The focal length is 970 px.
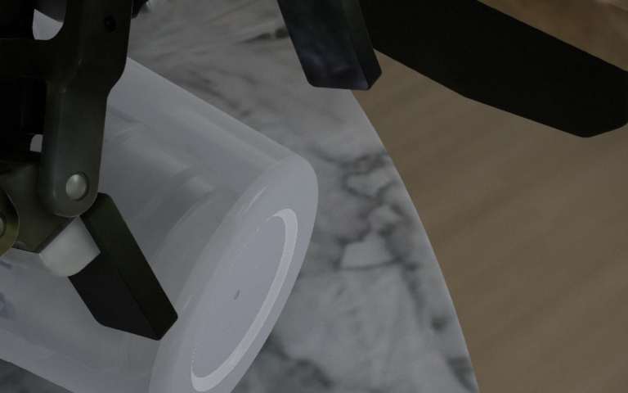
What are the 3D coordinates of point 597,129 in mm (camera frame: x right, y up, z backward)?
(129, 30, -441)

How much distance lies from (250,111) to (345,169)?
0.050 metres

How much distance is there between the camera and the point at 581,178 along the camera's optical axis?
1381 millimetres

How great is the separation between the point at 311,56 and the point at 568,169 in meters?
1.188

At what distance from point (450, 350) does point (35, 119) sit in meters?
0.168

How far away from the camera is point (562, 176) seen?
1385 millimetres

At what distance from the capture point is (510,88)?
0.462 meters

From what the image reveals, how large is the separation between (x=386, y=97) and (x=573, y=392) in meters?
0.558

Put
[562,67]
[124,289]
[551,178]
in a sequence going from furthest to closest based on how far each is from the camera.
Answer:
[551,178], [562,67], [124,289]

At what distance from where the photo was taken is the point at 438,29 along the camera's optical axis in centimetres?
47.2

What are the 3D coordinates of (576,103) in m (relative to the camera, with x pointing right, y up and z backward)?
(0.119, 0.042, -0.440)

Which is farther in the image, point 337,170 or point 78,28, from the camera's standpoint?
point 337,170

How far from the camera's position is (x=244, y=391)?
0.998ft

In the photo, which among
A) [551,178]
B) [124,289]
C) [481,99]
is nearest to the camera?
[124,289]

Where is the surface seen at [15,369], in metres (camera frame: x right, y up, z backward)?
(-0.096, -0.055, -0.311)

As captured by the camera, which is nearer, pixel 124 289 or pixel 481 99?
pixel 124 289

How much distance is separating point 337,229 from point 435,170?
1.061 meters

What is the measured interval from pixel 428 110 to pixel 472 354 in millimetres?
438

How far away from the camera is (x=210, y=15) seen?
43.3 cm

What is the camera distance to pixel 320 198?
14.12 inches

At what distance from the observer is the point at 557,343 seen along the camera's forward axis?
3.925 feet

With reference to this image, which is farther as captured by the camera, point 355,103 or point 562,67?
point 562,67

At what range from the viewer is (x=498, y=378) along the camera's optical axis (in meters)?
1.164
